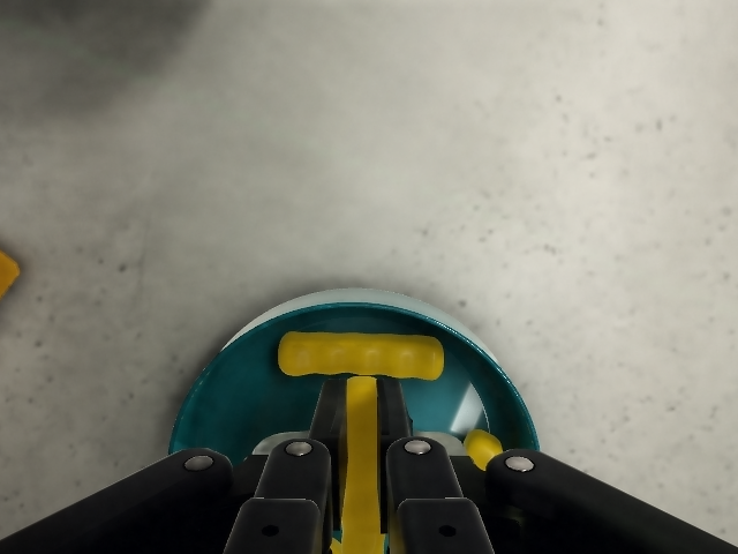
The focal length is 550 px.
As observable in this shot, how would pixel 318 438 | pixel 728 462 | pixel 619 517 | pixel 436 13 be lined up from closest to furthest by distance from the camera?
pixel 619 517
pixel 318 438
pixel 436 13
pixel 728 462

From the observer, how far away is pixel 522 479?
0.314ft

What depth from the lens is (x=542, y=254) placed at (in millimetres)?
180

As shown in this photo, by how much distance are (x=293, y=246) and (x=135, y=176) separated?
5.5cm

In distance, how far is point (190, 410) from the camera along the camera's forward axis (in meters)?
0.175

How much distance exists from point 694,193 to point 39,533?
190 mm

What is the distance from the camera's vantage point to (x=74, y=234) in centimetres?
18.1

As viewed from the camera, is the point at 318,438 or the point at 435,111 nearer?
the point at 318,438

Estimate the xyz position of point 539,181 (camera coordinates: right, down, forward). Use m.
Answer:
(0.054, -0.030, 0.176)

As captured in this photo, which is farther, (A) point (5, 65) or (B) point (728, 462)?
(B) point (728, 462)

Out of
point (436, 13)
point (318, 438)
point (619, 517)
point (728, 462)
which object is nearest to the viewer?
point (619, 517)

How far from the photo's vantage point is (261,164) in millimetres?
176

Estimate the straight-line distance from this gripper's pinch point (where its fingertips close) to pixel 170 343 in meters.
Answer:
0.076

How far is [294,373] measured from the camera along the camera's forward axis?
173mm

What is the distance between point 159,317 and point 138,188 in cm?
4.3

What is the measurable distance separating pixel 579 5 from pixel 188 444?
7.28 inches

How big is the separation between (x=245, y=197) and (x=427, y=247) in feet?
0.200

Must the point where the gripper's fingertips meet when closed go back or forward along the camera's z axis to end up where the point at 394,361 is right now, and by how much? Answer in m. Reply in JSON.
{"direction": "forward", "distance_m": 0.020}

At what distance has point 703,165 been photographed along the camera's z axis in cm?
17.4

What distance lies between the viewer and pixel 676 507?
195 millimetres

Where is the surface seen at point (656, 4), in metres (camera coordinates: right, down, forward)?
(0.086, -0.082, 0.166)

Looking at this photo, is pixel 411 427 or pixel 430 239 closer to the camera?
pixel 411 427

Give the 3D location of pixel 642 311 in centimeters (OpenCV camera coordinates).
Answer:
(9.0, 1.1, 18.3)

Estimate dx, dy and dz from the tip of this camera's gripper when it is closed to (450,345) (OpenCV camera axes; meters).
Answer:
(0.028, -0.015, 0.031)

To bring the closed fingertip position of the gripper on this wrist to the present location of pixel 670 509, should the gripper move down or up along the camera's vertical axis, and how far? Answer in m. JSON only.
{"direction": "down", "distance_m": 0.044}

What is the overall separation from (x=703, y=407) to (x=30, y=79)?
9.64 inches

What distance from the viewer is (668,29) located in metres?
0.167
